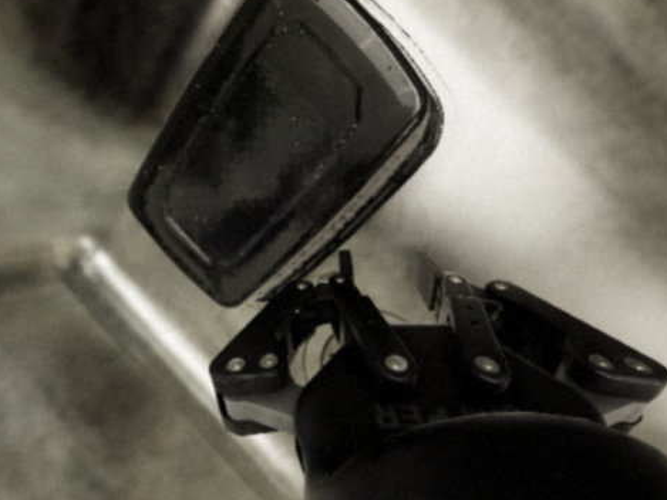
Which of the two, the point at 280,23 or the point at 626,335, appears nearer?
the point at 280,23

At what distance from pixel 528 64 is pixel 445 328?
0.528 ft

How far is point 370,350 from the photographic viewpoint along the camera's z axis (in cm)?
7.7

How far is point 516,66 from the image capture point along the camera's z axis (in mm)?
148

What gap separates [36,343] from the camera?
0.179 metres

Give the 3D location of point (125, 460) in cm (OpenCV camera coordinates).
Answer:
(-13.9, 14.2, 16.9)

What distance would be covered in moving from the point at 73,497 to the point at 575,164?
1.149 feet

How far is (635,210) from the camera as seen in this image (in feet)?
0.482

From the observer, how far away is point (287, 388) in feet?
0.261

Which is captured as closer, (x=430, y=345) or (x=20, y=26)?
(x=430, y=345)

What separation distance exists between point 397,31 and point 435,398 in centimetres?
19.8

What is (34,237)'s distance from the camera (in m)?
0.201

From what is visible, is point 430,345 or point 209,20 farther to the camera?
point 209,20

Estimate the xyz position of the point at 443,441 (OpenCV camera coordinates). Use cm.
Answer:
(1.6, 2.9, 3.8)

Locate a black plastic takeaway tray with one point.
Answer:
(229,129)

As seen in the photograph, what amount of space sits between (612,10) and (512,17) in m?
0.043

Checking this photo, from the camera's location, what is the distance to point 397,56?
4.70 inches

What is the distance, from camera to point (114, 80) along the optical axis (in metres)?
0.164
